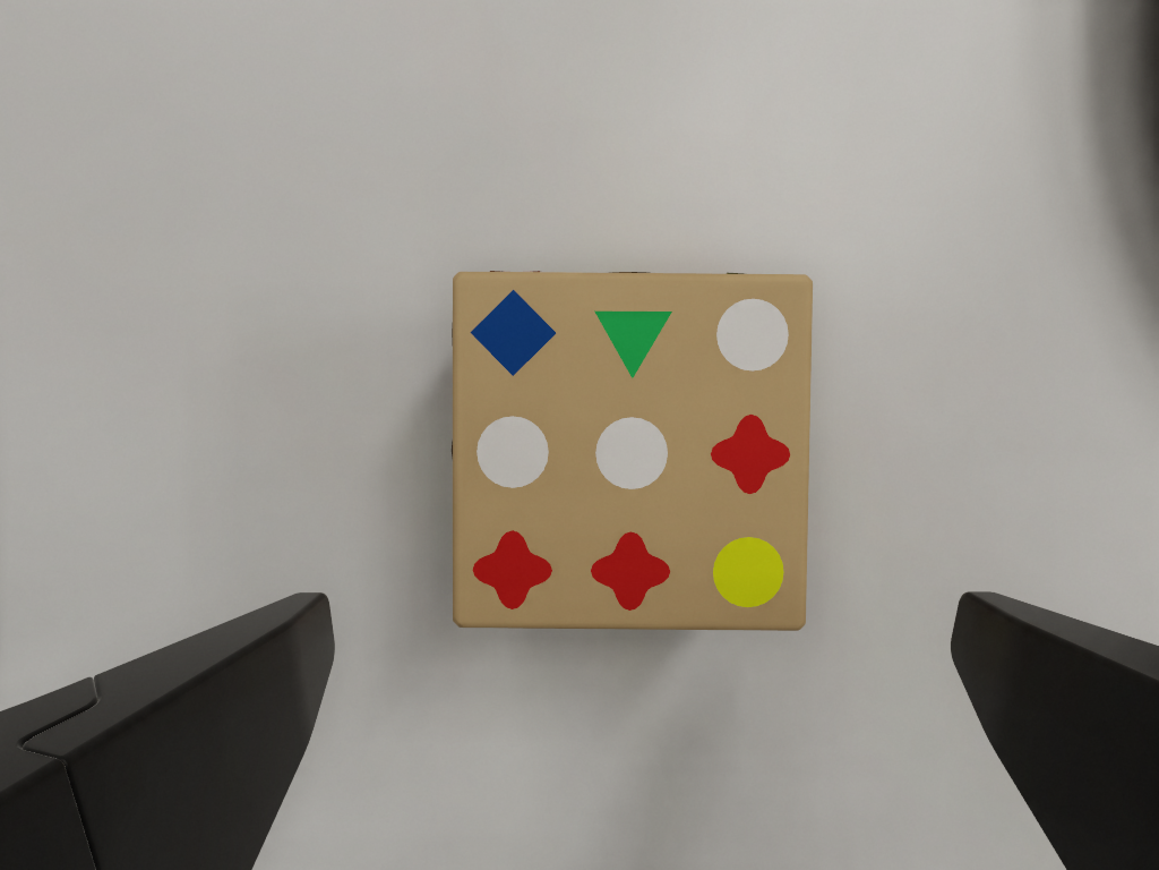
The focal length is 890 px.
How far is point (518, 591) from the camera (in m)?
0.139
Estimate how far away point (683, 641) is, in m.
0.196
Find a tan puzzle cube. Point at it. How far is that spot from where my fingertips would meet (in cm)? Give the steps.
Where the fingertips would meet: pixel (643, 614), depth ≈ 12.2 cm
Tan puzzle cube: pixel (683, 446), depth ≈ 13.8 cm
Ahead = object depth − fingertip depth = 13.8 − 12.2 = 1.6 cm
Right of the fingertips ≈ 0.7 cm
Down from the fingertips ≈ -2.3 cm
Straight-line distance = √(ahead² + right² + down²) = √(1.6² + 0.7² + (-2.3)²) = 2.9 cm
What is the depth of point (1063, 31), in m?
0.189
